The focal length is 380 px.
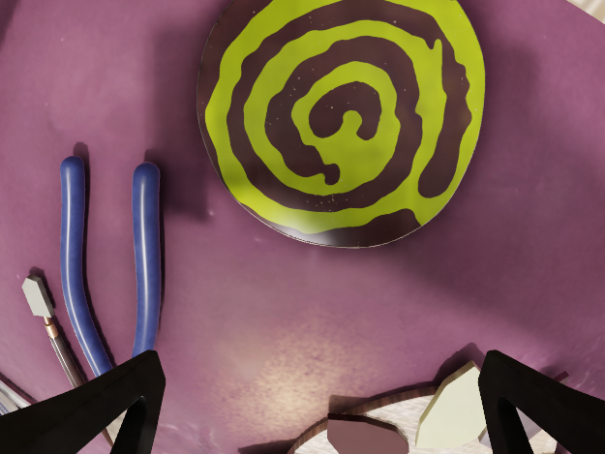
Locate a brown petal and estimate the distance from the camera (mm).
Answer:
(376,450), 189 mm

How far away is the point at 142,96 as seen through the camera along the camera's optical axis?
0.455 feet

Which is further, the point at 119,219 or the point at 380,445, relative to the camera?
the point at 380,445

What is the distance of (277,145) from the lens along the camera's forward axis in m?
0.136

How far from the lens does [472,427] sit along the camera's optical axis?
180 millimetres

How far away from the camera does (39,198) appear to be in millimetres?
158

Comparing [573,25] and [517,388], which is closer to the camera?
[517,388]

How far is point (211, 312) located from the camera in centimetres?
17.4

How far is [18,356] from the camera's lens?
0.203 meters

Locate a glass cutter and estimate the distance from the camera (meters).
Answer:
[32,284], 0.168 meters

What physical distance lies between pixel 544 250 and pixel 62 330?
0.264 m

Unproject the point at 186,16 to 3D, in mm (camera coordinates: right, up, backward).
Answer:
(-46, 81, -127)

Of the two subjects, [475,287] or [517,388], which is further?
[475,287]

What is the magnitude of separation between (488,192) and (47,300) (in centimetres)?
22.8

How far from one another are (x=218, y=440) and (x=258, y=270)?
132 millimetres

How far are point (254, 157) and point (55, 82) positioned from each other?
0.333 ft

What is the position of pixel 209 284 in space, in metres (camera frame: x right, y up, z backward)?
(-0.042, -0.026, -0.168)

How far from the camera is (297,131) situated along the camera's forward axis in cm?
13.4

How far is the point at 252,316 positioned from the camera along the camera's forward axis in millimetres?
173

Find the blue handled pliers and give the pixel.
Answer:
(71, 217)

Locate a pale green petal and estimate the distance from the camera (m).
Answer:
(447, 428), 0.181 m
